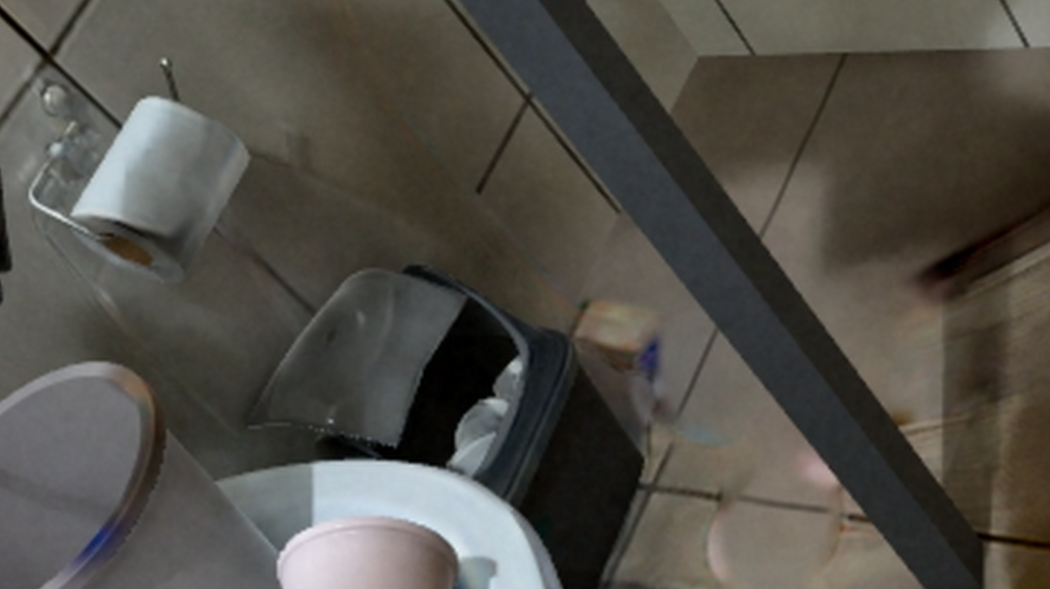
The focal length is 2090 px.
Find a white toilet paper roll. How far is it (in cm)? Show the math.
Pixel: (150, 208)
Edges: (116, 265), (202, 113)
Span in the image = √((202 - 116)² + (265 - 113)²) = 175 px
True span ≈ 13.4 cm
Depth = focal length × true span / span in the image = 2090 × 13.4 / 175 = 160.0 cm
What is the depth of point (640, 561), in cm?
178.4
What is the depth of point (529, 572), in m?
1.273
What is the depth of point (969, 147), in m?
1.927
